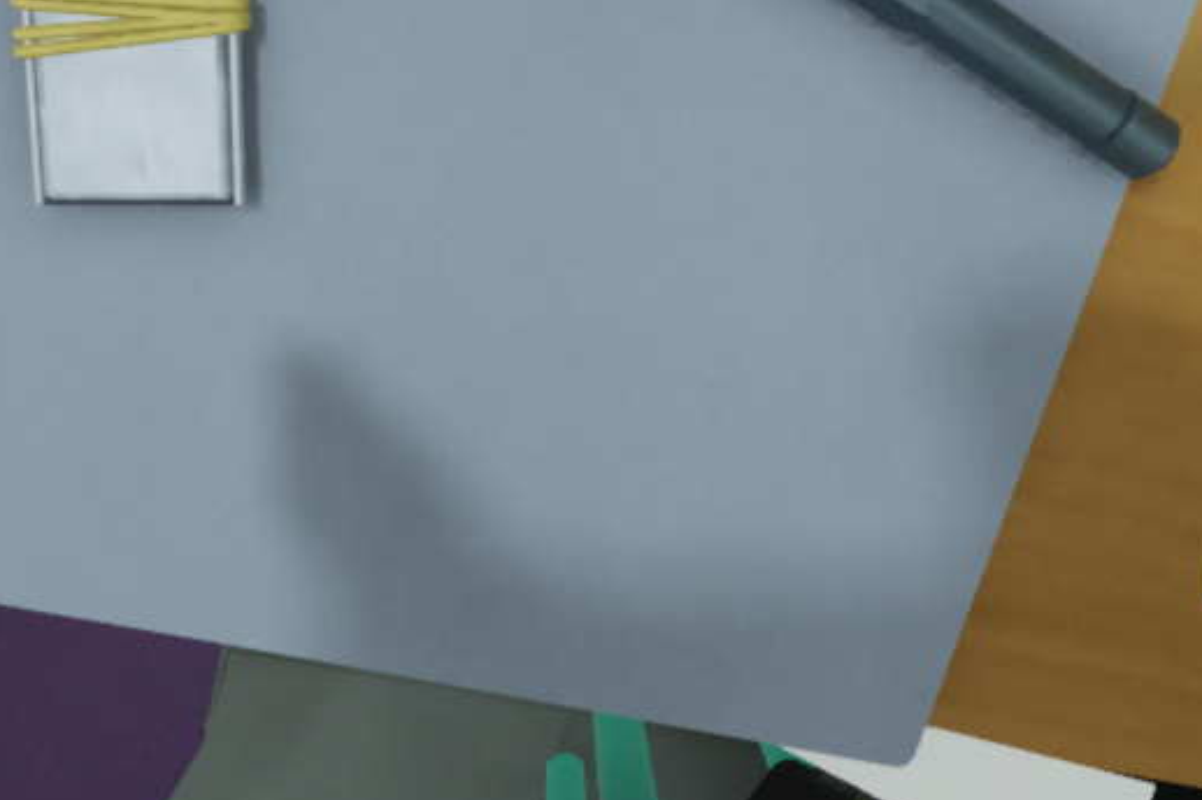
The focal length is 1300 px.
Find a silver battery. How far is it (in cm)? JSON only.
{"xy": [161, 145], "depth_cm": 14.7}
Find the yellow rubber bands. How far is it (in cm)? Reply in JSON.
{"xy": [170, 17], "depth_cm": 14.3}
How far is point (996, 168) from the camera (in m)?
0.163
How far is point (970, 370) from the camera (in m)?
0.169
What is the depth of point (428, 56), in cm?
15.3
